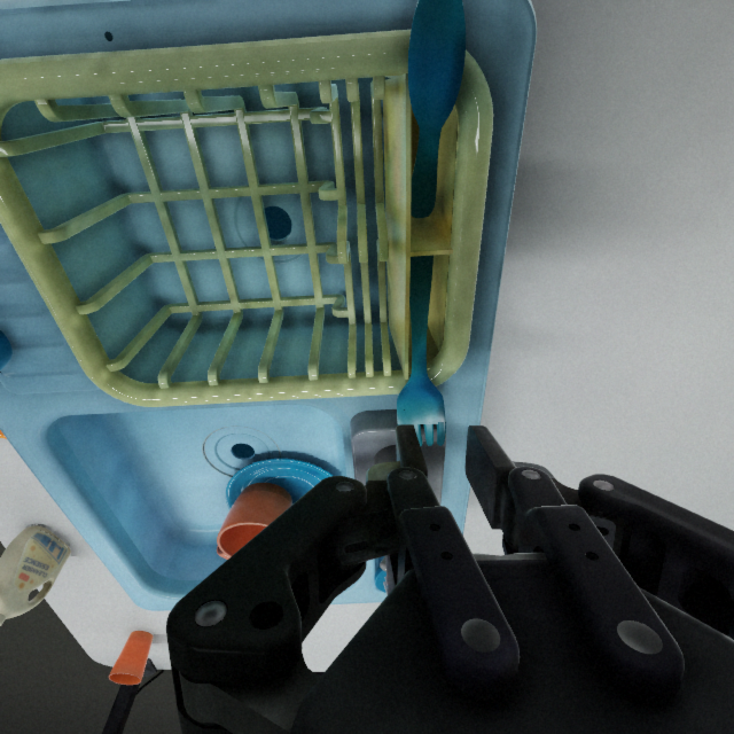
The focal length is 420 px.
Prompt: am i right that the blue toy fork @ (423,400) is further from camera than the yellow-green drying rack @ (182,69)
Response: yes

Prompt: am i right that the orange cup @ (130,663) is further from camera than the blue utensil @ (434,49)
Response: yes

Prompt: am i right that the surface at (526,555) is further from camera than the cream toy @ (36,555)
Response: no

